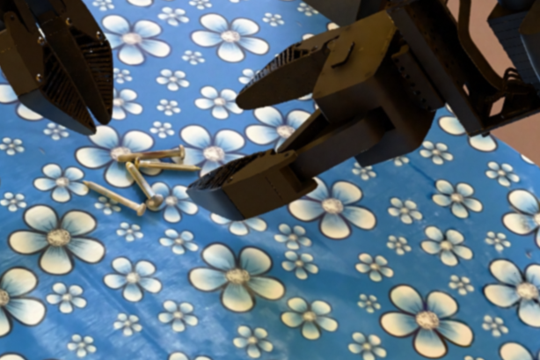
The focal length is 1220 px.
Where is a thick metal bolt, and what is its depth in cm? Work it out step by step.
Position in the image: (164, 154)
Endpoints: (121, 154), (185, 152)
Span in the image = √((185 − 121)² + (154 − 152)²) = 64 px
True span ≈ 4.5 cm
Distance from the camera = focal length × true span ÷ span in the image = 1220 × 4.5 ÷ 64 = 85.8 cm
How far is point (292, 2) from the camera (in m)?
1.017
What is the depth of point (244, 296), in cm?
80.4
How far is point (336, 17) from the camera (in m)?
1.091
